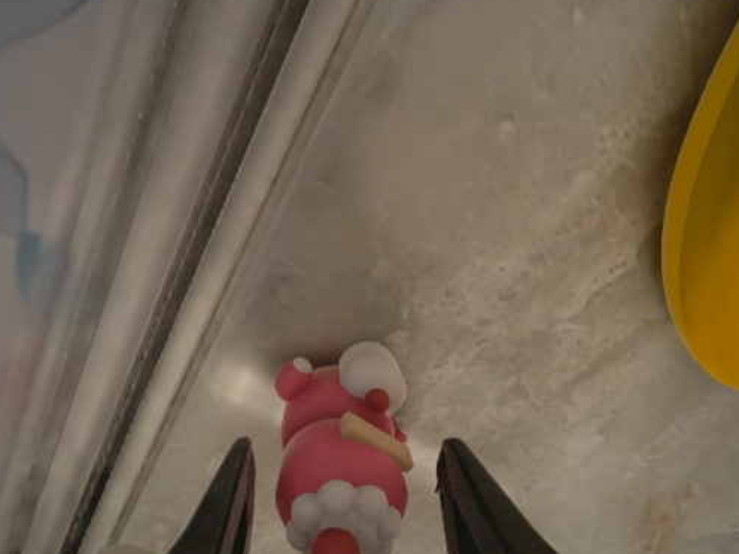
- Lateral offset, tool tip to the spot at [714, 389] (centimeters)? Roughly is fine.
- 13 cm right
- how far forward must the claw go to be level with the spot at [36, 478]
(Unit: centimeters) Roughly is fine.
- about 5 cm
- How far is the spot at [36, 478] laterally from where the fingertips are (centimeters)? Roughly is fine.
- 16 cm left
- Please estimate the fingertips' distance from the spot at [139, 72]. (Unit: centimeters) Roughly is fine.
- about 14 cm
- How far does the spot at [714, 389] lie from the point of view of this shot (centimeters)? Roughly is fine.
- about 14 cm
